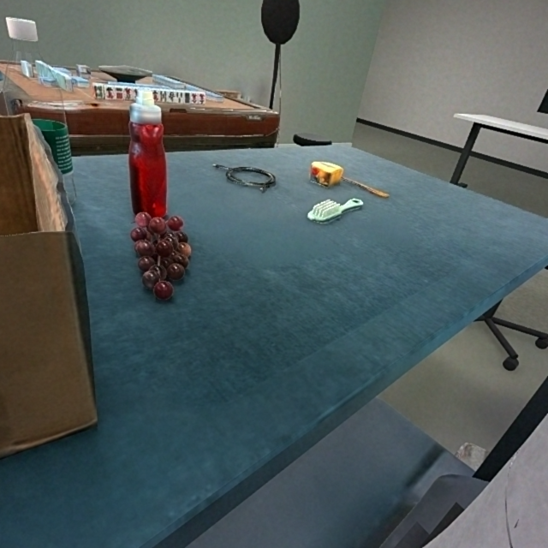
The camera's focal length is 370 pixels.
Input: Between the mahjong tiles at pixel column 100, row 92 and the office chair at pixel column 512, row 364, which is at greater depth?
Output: The office chair.
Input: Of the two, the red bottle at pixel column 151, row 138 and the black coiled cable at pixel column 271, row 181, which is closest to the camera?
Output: The red bottle.
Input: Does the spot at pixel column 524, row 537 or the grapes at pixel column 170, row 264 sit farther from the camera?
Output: The grapes at pixel column 170, row 264.
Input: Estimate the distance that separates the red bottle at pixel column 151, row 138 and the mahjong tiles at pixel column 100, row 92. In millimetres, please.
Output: About 1000 mm.
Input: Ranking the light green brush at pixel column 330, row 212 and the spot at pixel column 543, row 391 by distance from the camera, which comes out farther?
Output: The light green brush at pixel column 330, row 212.
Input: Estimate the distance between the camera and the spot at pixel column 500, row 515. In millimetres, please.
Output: About 95 mm.
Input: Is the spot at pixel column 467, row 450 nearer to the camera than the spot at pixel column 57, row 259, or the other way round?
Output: The spot at pixel column 57, row 259.
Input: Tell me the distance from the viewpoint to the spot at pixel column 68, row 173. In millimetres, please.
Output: About 514 mm.
